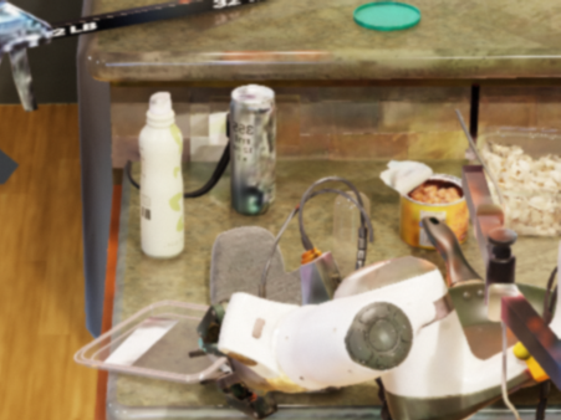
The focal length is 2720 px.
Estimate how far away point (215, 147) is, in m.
3.477
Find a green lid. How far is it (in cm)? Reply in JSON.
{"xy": [386, 11], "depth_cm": 347.0}
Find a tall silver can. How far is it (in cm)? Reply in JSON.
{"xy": [253, 189], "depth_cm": 332.2}
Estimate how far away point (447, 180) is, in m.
3.293
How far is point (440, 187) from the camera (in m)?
3.307
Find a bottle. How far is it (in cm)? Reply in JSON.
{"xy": [163, 136], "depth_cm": 317.3}
